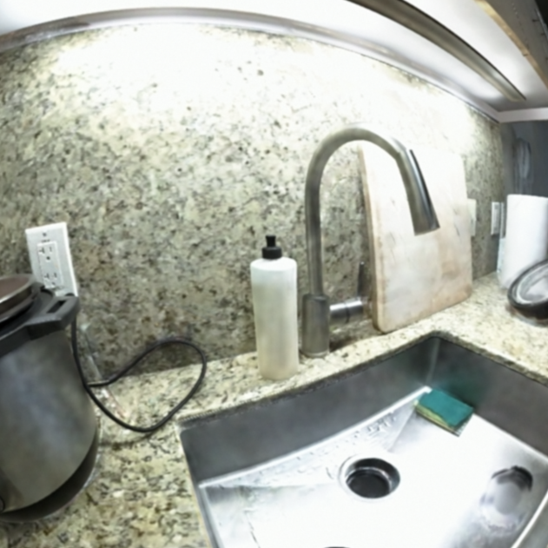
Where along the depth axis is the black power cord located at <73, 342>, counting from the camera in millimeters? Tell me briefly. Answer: That's 253 millimetres.
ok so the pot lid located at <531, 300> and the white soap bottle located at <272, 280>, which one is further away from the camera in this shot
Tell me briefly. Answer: The pot lid, I'd say.
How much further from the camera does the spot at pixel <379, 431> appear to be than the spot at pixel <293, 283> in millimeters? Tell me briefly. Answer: 77 millimetres.
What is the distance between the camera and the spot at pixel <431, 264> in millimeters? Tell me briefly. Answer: Estimated at 553 millimetres.
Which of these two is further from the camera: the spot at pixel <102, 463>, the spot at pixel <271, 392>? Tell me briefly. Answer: Farther: the spot at pixel <271, 392>
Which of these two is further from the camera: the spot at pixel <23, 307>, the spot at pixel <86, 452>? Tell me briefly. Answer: It would be the spot at pixel <86, 452>.
